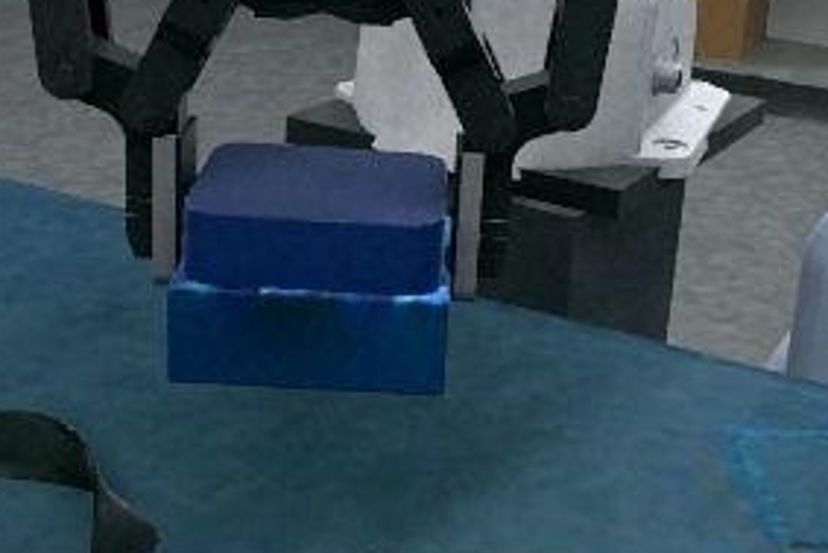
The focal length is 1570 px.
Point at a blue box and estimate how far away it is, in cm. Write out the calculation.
Location: (332, 273)
Edge pixels: (182, 261), (447, 274)
Span in the image = √((447 − 182)² + (274 − 261)²) = 265 px
True span ≈ 6.0 cm
Distance from the camera = focal length × true span / span in the image = 1570 × 6.0 / 265 = 35.5 cm
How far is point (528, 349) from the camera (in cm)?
53.0
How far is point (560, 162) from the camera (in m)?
0.693
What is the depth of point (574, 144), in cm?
69.4
